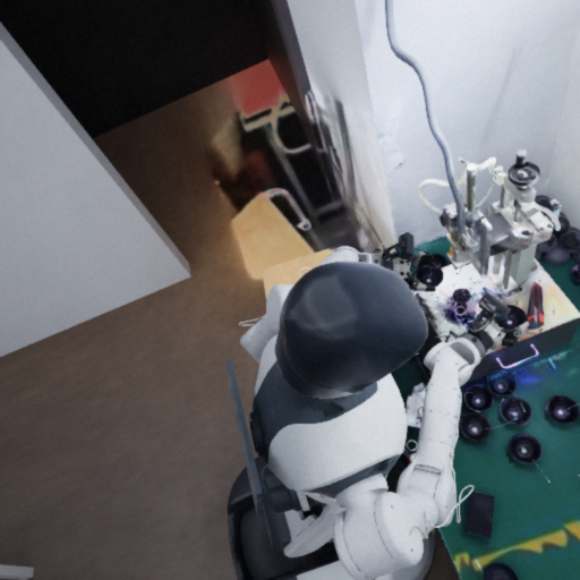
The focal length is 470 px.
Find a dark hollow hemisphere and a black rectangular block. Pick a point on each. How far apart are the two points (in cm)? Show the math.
Dark hollow hemisphere: pixel (514, 410), depth: about 131.1 cm
Black rectangular block: pixel (480, 503), depth: about 119.8 cm
Gap in the image plane: about 24.9 cm
Depth gap = 131.1 - 119.8 = 11.3 cm
Straight-line distance = sqrt(gap in the image plane^2 + depth gap^2) = sqrt(24.9^2 + 11.3^2) = 27.3 cm
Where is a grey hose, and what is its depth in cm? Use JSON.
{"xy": [401, 57], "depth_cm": 96.6}
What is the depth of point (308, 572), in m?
1.57
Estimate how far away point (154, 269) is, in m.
2.82
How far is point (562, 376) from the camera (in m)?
1.33
